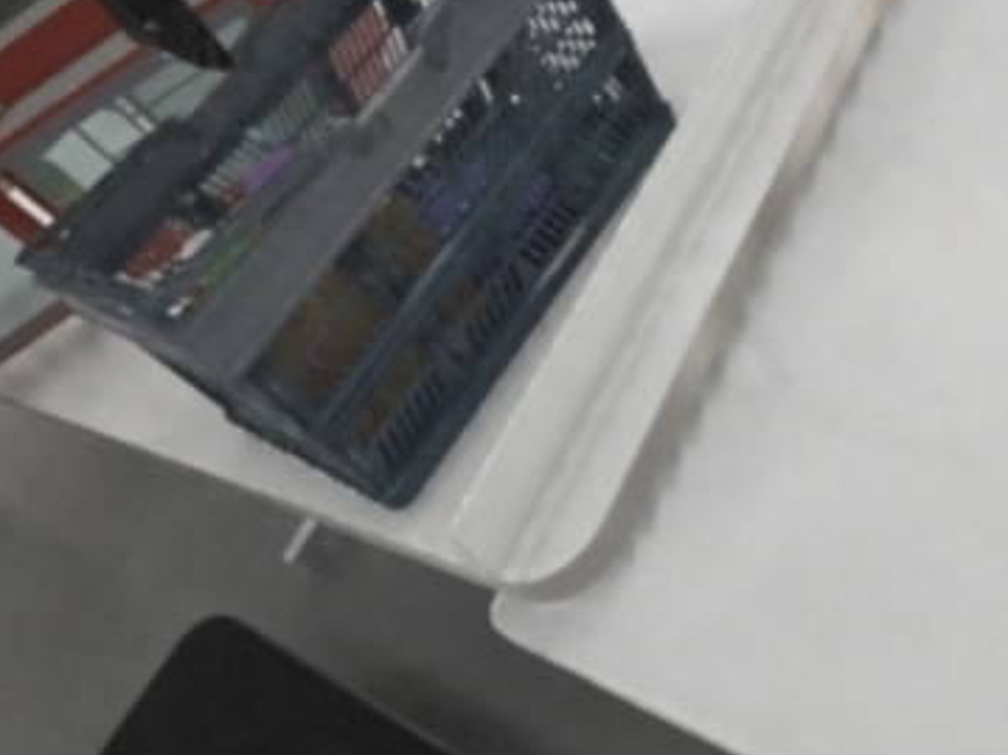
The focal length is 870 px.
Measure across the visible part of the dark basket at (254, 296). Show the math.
Actual size ≈ 25.4 cm
Edge pixels: (236, 41), (570, 274)
Size in pixels = √((570 − 236)² + (274 − 41)²) = 407 px
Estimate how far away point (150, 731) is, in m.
1.147
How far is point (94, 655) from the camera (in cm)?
177.9
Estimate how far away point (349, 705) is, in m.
1.016
